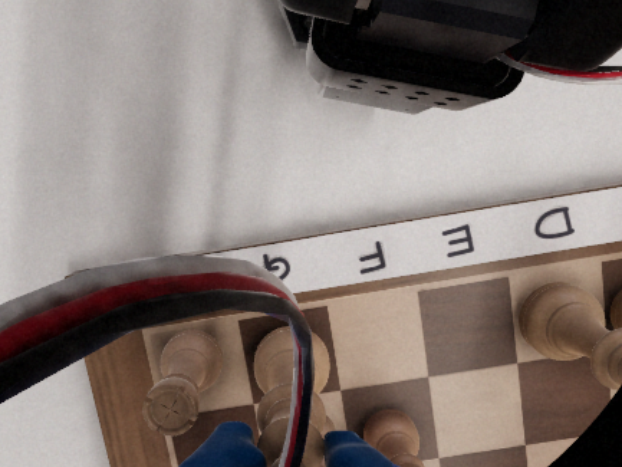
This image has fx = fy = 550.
**distance from camera to the light tan rook at (175,413)? No need to be exact. Tell me briefly.**
The depth is 19cm.

**Tell me the distance from the camera to the light tan queen at (562,309). No need to be exact. Tell me briefly.**
I'd estimate 23cm.

**What's the distance from my viewpoint to the spot at pixel (550,142)? No need to be exact. Tell me briefly.**
Around 25cm.

**How much distance separates the camera from the spot at pixel (9,72)? No need to be exact. Tell me briefly.**
Its depth is about 23cm.

